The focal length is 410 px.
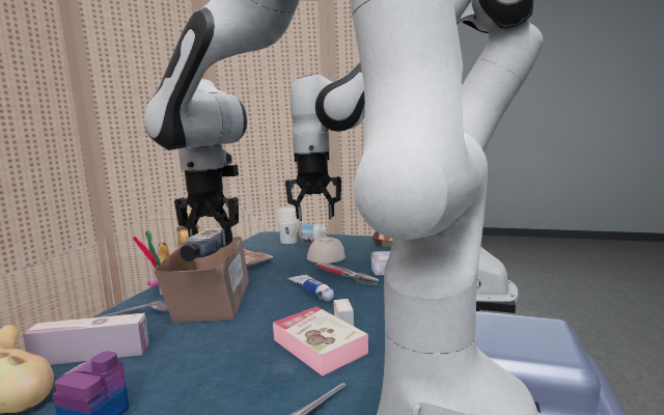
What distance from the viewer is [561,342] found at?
27.69 inches

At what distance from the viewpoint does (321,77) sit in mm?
950

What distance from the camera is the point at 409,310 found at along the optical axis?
0.466m

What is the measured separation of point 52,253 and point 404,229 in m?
1.483

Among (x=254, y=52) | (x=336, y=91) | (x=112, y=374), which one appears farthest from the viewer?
(x=254, y=52)

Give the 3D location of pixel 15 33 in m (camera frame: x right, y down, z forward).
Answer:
(-0.999, -0.548, 1.299)

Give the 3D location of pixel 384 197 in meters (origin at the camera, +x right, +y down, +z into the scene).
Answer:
(0.047, -0.009, 0.374)

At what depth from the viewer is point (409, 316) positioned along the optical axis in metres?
0.467

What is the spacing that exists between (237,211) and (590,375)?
693 mm

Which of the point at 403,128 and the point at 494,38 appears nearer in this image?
the point at 403,128

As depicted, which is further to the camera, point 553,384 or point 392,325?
point 553,384

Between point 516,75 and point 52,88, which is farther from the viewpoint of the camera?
point 52,88

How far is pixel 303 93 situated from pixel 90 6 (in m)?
1.084

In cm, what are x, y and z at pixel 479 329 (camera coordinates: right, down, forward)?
(27.3, 22.5, 76.0)

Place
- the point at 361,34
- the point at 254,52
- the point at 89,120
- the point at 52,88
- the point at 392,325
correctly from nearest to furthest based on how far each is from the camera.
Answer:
the point at 361,34 < the point at 392,325 < the point at 52,88 < the point at 89,120 < the point at 254,52

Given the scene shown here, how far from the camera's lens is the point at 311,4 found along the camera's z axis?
178.5 centimetres

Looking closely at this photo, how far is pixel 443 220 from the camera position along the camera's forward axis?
38.4 cm

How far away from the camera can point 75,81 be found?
147.9 centimetres

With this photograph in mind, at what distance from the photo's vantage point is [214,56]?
0.625m

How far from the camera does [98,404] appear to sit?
57.1cm

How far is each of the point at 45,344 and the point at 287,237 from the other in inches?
32.75

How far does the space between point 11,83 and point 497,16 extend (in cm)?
141.8

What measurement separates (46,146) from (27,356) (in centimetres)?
101.5
